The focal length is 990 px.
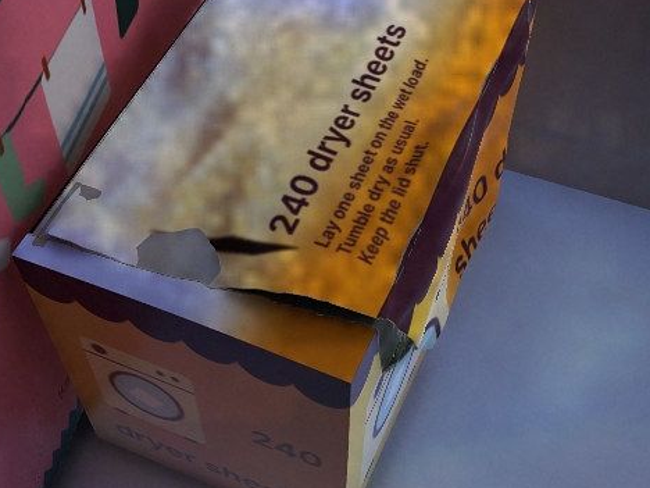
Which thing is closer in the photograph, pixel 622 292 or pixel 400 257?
pixel 400 257

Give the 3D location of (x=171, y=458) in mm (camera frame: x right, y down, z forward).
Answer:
(-57, 79, 370)

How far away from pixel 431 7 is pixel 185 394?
151mm

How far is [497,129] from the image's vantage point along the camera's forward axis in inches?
13.74

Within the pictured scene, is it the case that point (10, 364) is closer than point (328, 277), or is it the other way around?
point (328, 277)

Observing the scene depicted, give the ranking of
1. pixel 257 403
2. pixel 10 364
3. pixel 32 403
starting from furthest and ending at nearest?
pixel 32 403 → pixel 10 364 → pixel 257 403

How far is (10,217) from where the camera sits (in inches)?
11.43

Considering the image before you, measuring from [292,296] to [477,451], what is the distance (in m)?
0.143

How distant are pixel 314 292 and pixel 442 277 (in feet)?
0.209

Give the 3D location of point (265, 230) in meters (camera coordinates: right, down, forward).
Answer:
(-0.017, -0.004, 0.284)

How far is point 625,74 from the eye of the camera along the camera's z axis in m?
0.422

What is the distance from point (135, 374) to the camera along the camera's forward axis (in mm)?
318

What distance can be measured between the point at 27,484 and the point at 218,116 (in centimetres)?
15.0

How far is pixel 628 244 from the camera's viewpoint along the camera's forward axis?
1.431 ft

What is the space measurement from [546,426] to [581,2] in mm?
178

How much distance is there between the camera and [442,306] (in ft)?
1.128

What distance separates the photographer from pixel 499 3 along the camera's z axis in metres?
0.334

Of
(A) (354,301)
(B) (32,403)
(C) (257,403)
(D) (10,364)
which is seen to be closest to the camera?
(A) (354,301)

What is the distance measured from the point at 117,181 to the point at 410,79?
0.320 feet

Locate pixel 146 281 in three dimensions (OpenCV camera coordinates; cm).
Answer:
(-5.0, 1.0, 27.8)

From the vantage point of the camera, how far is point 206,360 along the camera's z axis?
28.7 cm

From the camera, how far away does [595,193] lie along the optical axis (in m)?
0.452

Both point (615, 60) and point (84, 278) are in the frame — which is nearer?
point (84, 278)
